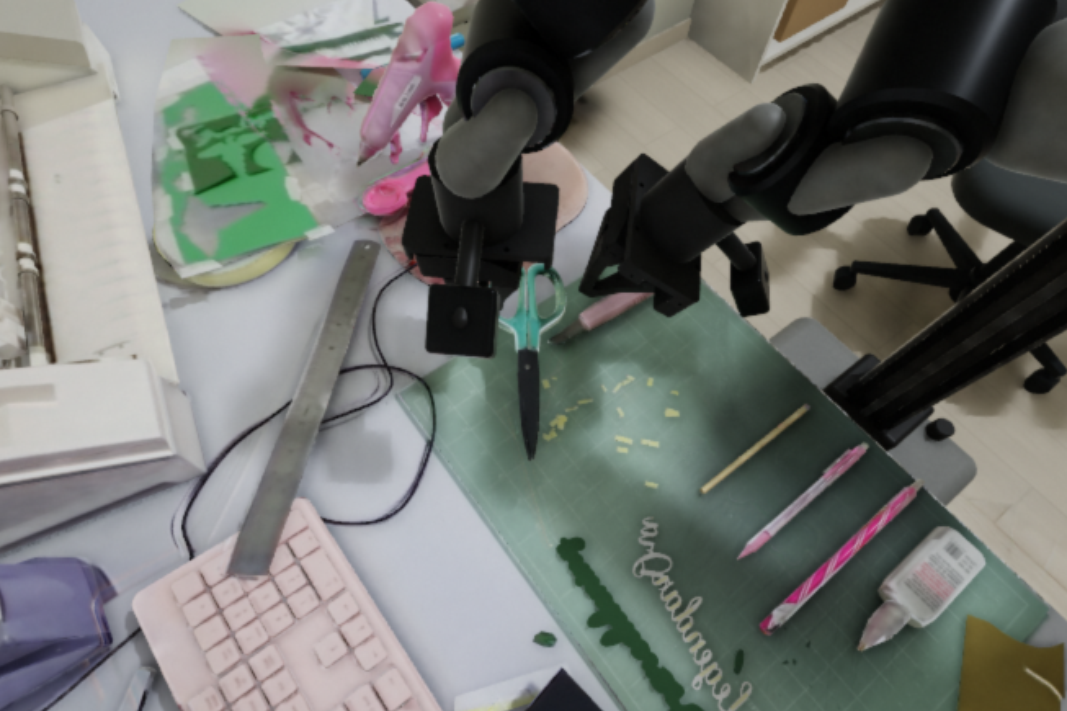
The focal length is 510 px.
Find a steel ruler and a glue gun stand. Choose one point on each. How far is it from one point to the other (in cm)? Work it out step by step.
Steel ruler: at (348, 288), depth ≈ 48.3 cm
Glue gun stand: at (384, 200), depth ≈ 51.0 cm
Difference in the image plane ≈ 9.9 cm
Depth difference = 51.0 - 48.3 = 2.7 cm
Distance = √(difference in the image plane² + depth difference²) = √(9.9² + 2.7²) = 10.3 cm
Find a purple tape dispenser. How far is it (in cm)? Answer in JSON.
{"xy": [43, 615], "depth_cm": 33.4}
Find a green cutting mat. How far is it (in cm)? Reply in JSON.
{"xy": [734, 383], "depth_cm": 45.3}
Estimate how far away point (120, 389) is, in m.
0.36
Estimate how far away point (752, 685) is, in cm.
36.3
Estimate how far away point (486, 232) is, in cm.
32.6
